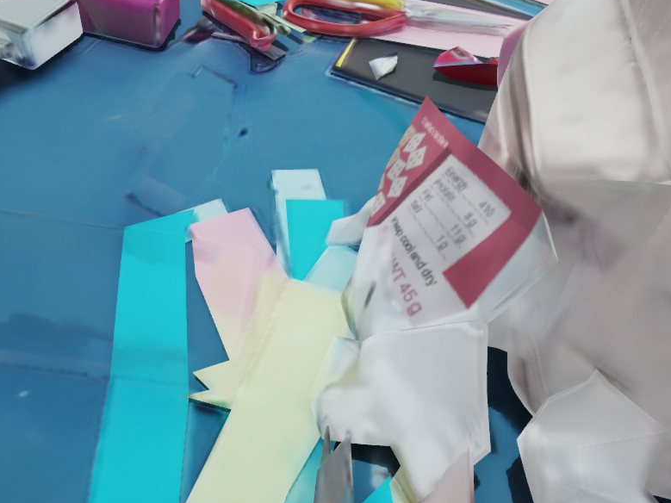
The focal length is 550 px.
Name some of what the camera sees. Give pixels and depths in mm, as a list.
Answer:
- white charger (50,18): 375 mm
- white tissue (402,401): 231 mm

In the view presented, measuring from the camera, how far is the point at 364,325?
266 millimetres

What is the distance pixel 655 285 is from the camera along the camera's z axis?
0.620 ft

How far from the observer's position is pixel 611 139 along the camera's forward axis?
7.42 inches

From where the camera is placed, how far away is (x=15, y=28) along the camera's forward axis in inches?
14.08

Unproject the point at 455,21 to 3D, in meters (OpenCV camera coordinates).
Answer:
(0.106, -0.204, 0.505)

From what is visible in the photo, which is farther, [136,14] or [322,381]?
[136,14]

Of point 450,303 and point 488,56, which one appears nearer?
point 450,303

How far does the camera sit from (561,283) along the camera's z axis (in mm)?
223

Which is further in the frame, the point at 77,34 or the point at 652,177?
the point at 77,34

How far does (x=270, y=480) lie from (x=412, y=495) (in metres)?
0.061

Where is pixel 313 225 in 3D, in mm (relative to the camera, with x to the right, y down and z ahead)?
(-13, -15, 327)

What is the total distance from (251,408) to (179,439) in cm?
3.3

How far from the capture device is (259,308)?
0.280m

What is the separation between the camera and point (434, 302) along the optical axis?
9.35 inches

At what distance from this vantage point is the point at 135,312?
267 mm

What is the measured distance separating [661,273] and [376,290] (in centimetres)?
11.8

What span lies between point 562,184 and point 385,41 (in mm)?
326
